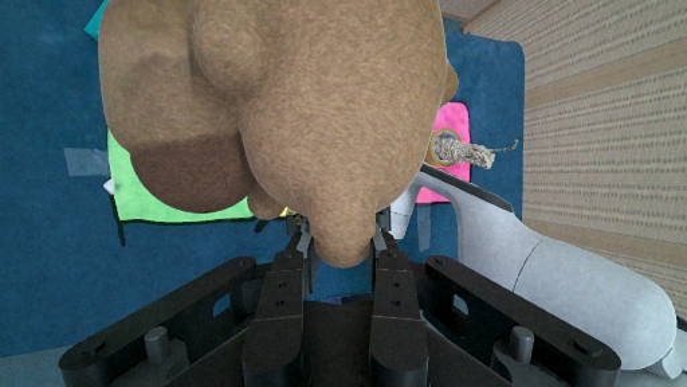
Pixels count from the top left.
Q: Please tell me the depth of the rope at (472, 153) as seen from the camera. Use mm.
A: ~663 millimeters
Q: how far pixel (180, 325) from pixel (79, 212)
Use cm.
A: ~66.8 centimeters
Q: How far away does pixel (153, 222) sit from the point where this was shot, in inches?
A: ~23.0 inches
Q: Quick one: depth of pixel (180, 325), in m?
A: ~0.081 meters
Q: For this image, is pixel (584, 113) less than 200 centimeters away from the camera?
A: yes
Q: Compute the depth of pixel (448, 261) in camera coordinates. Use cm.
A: ~10.8 centimeters
